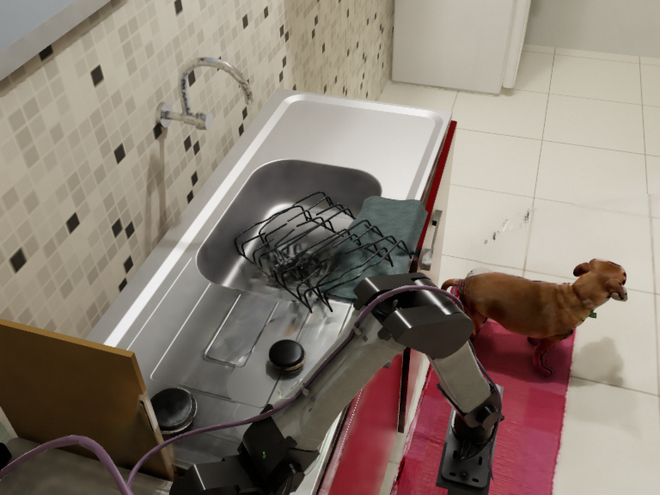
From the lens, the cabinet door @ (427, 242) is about 1.60 m away.
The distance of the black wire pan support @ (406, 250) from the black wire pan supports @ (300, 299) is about 0.24 m.
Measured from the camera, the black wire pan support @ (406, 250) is 1.34 m away.
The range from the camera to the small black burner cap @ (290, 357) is 1.20 m.
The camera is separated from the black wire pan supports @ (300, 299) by 1.31 m.
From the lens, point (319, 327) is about 1.29 m away.
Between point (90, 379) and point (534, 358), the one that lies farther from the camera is point (534, 358).
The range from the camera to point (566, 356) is 2.24 m.
